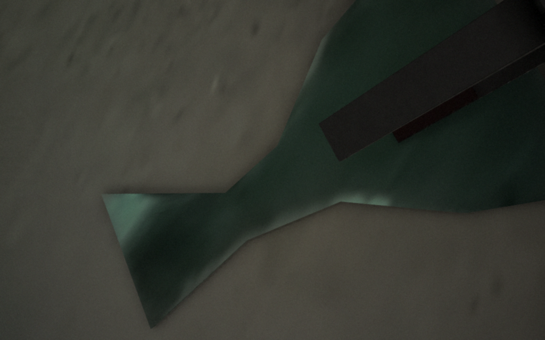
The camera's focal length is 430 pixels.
Input: How far off is point (424, 5) from point (393, 203)? Give it in inches. Number only.
Output: 5.3
Input: Depth of point (390, 36) from the viewer? Give it in inches. Number only.
Output: 11.5
Input: Find the distance between point (354, 166) and the camera. Give it in inches. Number only.
Output: 11.6
Input: Would you say point (424, 5) sits under 20 in away from the camera?
Output: yes
Input: If I'm looking through this camera, how far away is point (189, 256)? Give it in inches. Number only.
Output: 12.6
Input: Where along the depth axis is point (137, 243), counting from the camera? Give it in inches. Number only.
Output: 13.0
